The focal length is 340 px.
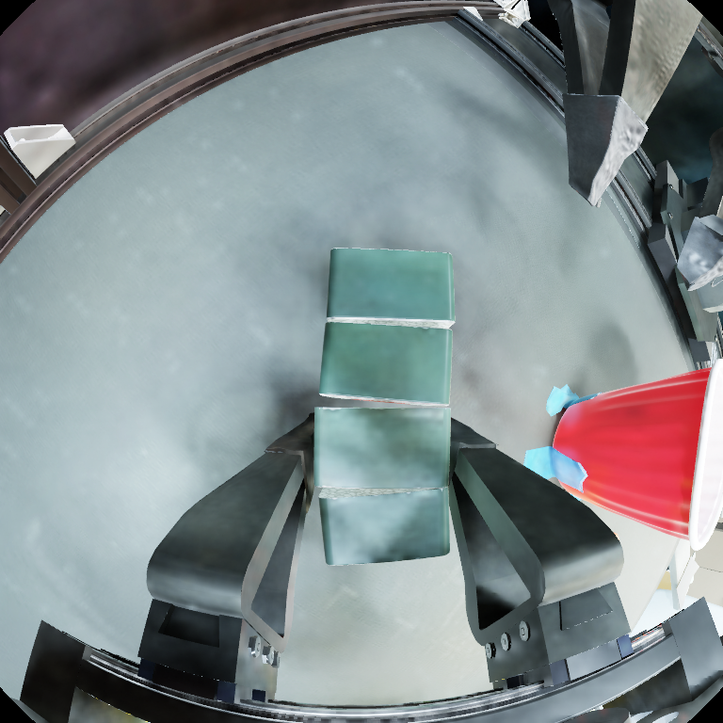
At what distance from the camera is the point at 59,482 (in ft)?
0.347

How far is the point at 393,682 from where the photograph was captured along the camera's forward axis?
0.477 feet

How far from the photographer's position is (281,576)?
78 mm

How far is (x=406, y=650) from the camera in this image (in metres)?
0.150

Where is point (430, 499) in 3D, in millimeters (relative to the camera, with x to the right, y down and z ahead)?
(19, 38, 85)

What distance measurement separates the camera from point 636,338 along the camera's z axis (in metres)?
0.246

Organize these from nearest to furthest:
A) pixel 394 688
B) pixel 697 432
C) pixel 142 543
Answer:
pixel 697 432 < pixel 142 543 < pixel 394 688

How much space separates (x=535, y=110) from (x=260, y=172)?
0.289 metres

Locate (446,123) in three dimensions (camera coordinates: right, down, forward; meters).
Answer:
(0.061, -0.170, 0.193)

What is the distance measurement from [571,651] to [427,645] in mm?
175

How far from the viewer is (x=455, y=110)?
0.198 metres

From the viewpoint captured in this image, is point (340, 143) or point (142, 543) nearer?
point (142, 543)

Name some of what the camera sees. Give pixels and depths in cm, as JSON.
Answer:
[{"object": "red cup", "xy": [646, 437], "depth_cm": 11.9}, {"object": "green block", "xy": [355, 436], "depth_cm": 8.7}]

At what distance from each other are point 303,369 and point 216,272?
0.199ft

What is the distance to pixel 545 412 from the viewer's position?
7.62 inches

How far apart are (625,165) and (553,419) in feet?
1.315

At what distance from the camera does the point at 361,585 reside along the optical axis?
147 millimetres

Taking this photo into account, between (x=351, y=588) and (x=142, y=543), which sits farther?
(x=351, y=588)
